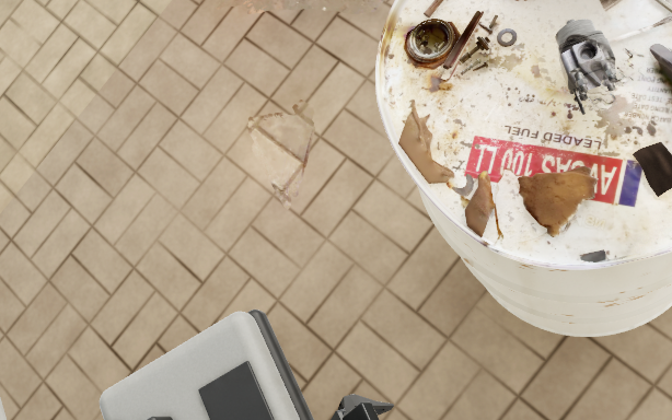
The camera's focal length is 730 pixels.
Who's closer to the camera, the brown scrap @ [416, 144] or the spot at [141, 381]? It's the brown scrap @ [416, 144].
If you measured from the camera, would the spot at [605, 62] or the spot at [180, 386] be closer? The spot at [605, 62], by the look of it.
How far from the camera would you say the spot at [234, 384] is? 1.77m from the camera.
